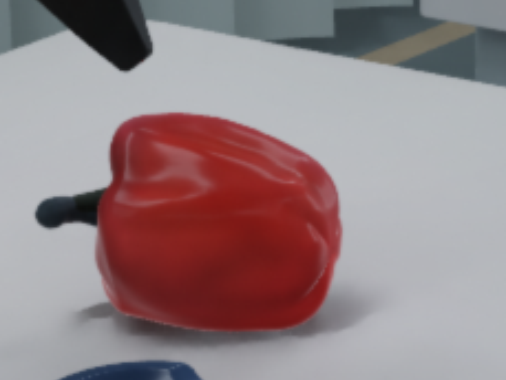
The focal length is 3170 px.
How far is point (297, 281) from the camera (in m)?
1.026
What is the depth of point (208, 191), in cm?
102.1
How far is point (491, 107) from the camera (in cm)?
125.5
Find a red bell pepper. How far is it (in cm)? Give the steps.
Location: (171, 215)
Endpoints: (80, 194), (339, 255)
Size in pixels = sqrt((339 - 80)^2 + (255 - 194)^2) = 266 px
True size: about 8.8 cm
Distance = focal length * true size / size in pixels = 3170 * 8.8 / 266 = 104.9 cm
